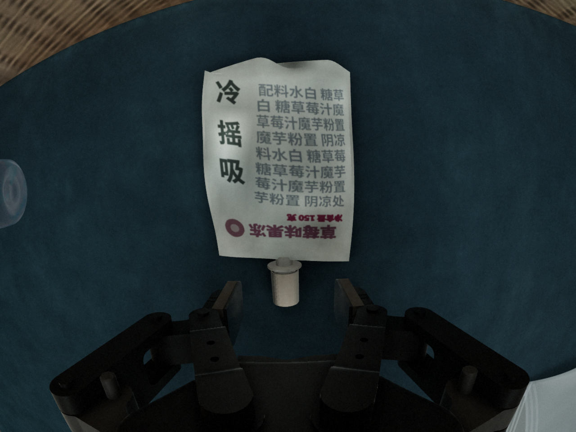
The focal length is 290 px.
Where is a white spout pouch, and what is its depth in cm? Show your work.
Position in the image: (274, 118)
Endpoints: (203, 168), (353, 163)
Size in pixels = √((353 − 203)² + (168 − 163)²) = 150 px
Real size ≈ 8.2 cm
Depth = focal length × real size / size in pixels = 290 × 8.2 / 150 = 15.9 cm
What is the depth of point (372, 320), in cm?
10.1
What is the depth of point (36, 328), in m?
0.19
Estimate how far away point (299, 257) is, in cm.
16.4
